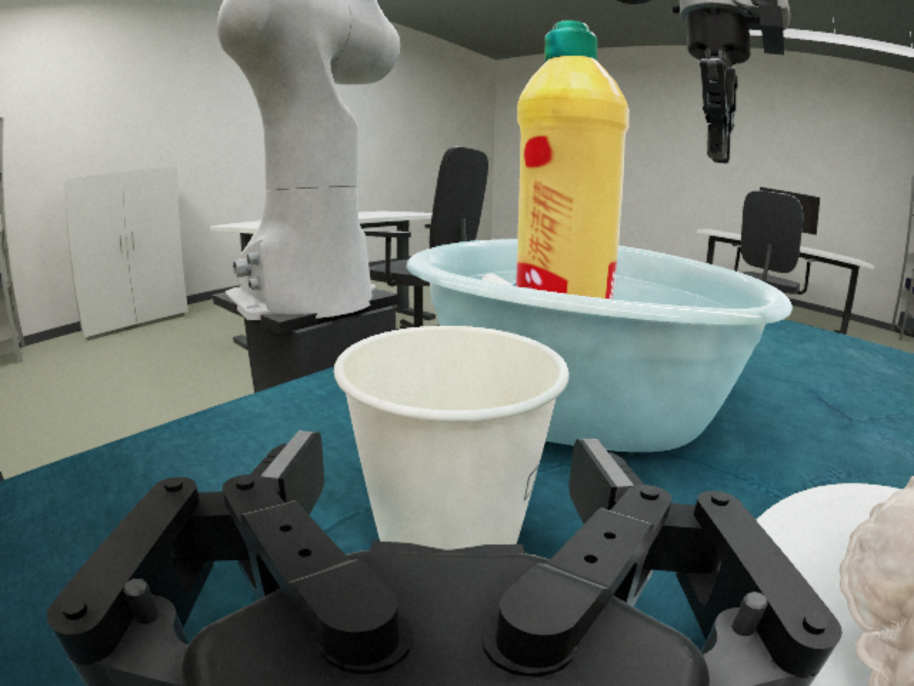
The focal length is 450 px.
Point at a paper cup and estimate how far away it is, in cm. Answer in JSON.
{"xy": [417, 440], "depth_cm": 11.6}
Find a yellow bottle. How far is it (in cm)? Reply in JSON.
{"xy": [574, 117], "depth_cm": 19.6}
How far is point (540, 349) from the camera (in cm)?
15.8
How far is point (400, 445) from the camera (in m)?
0.119
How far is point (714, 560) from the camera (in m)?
0.092
